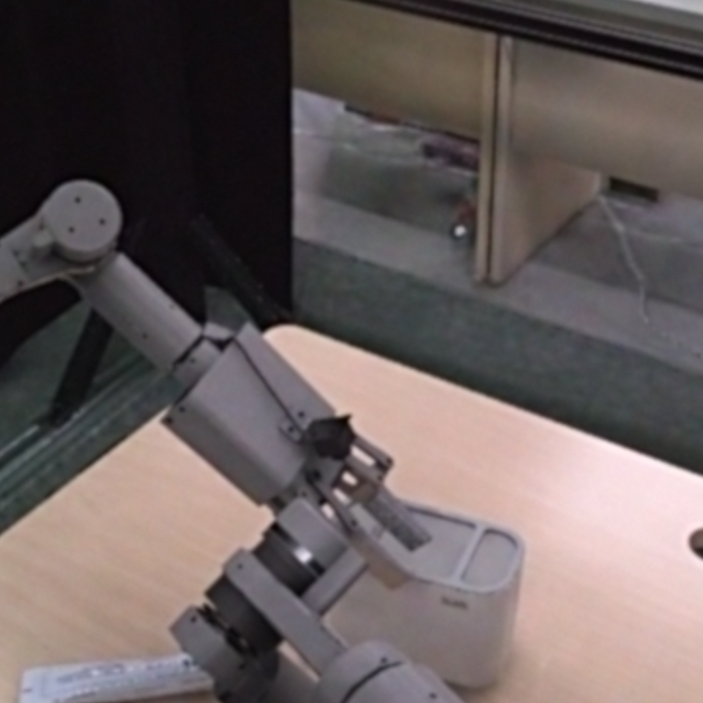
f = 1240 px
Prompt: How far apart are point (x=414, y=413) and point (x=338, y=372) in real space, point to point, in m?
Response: 0.11

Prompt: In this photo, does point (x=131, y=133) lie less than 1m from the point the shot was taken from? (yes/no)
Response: no

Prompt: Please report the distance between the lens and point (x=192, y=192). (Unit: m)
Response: 2.30

